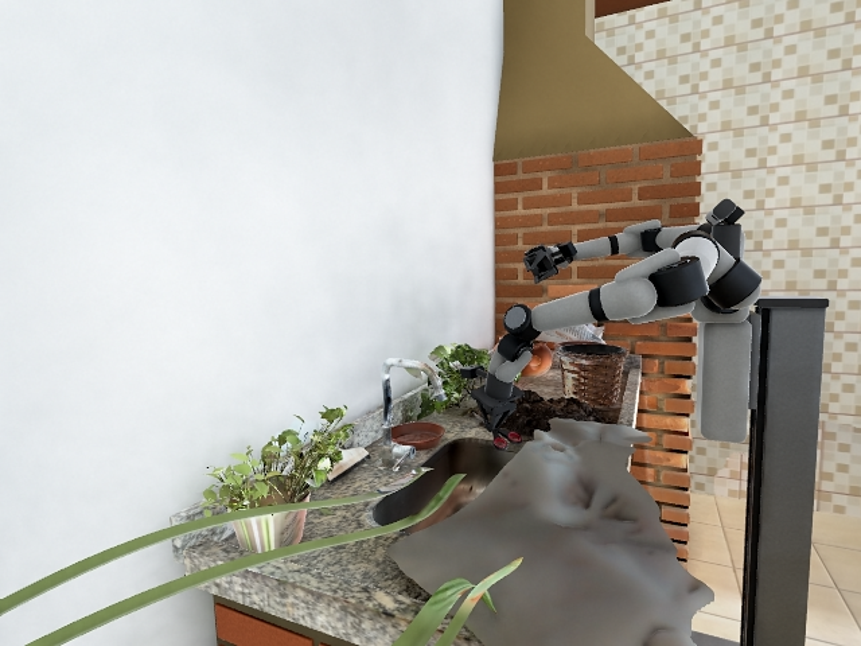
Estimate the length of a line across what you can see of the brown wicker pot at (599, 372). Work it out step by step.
True span ~ 16.8 cm
Edges: (561, 376), (621, 376)
Span in pixels = 621 - 561 = 60 px
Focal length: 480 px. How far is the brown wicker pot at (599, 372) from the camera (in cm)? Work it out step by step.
Distance from the camera = focal length * true span / span in pixels = 480 * 16.8 / 60 = 134.4 cm
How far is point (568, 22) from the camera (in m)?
1.989
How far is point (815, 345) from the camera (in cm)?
103.5
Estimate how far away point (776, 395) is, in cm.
107.6
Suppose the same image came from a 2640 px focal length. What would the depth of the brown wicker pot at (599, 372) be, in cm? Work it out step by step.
Distance from the camera = focal length * true span / span in pixels = 2640 * 16.8 / 60 = 739.2 cm
